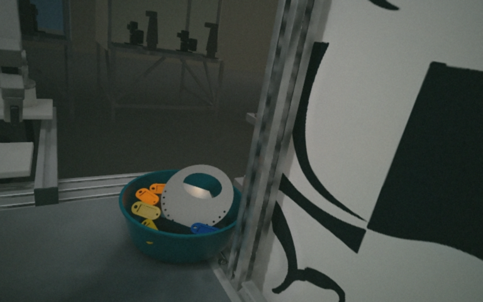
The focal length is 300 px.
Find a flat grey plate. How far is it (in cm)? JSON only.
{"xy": [202, 209], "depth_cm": 42.0}
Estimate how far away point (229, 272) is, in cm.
39.0
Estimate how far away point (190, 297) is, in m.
0.336
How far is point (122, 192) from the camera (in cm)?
40.9
